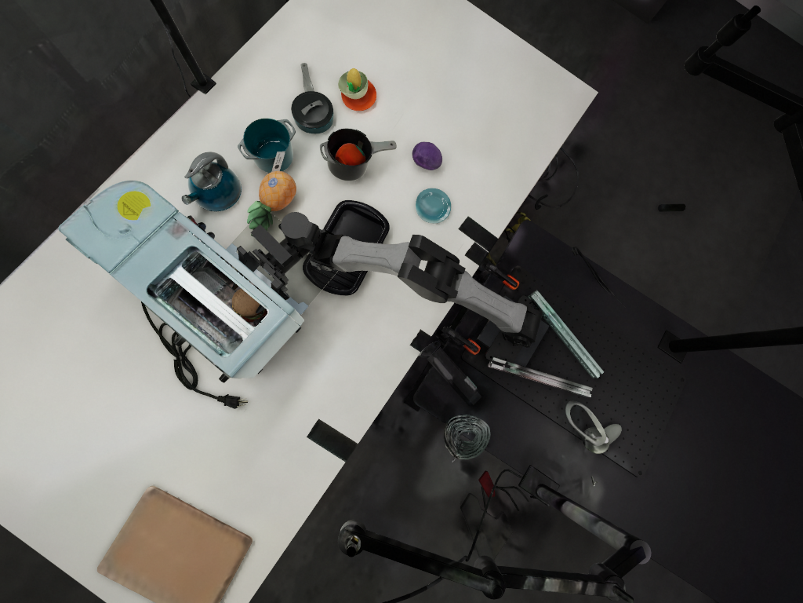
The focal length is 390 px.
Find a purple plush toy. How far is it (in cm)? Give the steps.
Location: (429, 155)
Edge pixels: (413, 148), (442, 162)
Apparent size = √((442 - 413)² + (162 - 148)²) = 32 px
True size ≈ 8.8 cm
Distance from the camera = focal length · true size / apparent size = 390 · 8.8 / 32 = 107.3 cm
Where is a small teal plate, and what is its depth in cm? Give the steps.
Location: (430, 211)
Edge pixels: (415, 206), (450, 206)
Apparent size = 450 - 415 = 35 px
True size ≈ 9.9 cm
Distance from the camera = focal length · true size / apparent size = 390 · 9.9 / 35 = 110.3 cm
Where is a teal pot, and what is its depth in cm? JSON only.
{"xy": [269, 143], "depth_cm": 106.5}
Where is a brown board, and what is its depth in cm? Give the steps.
Location: (139, 560)
Edge pixels: (122, 527), (229, 584)
Apparent size = √((229 - 122)² + (584 - 527)²) = 121 px
True size ≈ 26.5 cm
Distance from the camera = focal length · true size / apparent size = 390 · 26.5 / 121 = 85.4 cm
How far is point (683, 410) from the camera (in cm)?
105.6
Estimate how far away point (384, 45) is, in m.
1.167
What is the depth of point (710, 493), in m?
1.022
